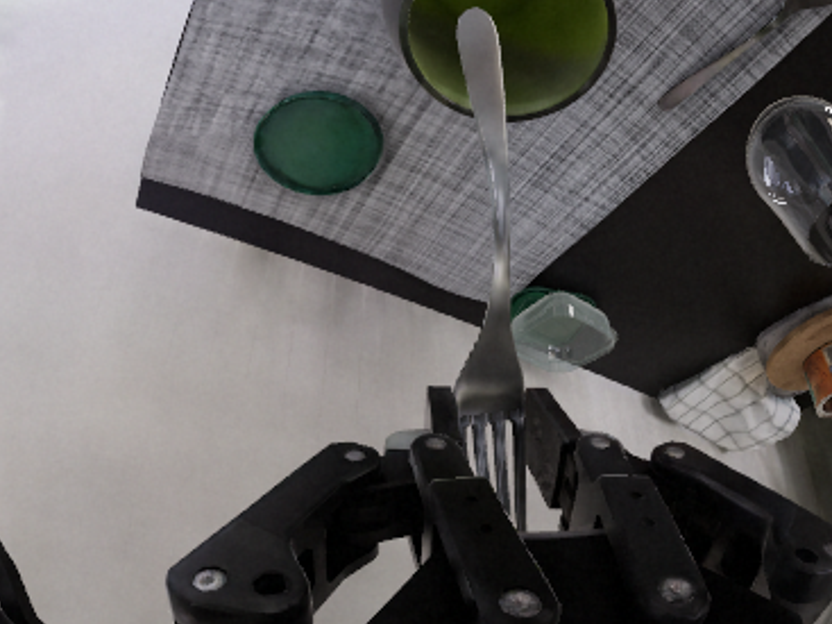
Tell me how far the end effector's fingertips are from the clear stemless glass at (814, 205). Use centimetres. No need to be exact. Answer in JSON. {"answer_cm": 26}
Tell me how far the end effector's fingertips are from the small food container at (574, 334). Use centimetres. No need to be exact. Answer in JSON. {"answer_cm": 39}
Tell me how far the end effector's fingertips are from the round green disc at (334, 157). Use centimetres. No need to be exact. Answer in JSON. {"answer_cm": 26}
